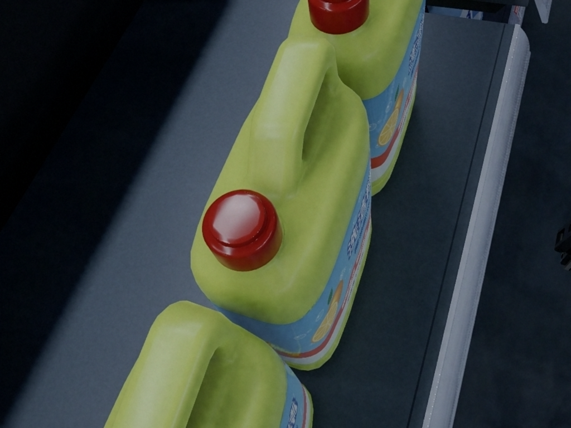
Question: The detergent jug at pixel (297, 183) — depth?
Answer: 10.2in

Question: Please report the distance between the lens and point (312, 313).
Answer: 11.0in

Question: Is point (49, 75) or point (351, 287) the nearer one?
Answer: Point (351, 287)

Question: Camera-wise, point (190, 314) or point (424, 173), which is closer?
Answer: Point (190, 314)

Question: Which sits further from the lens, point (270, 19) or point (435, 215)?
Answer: Point (270, 19)

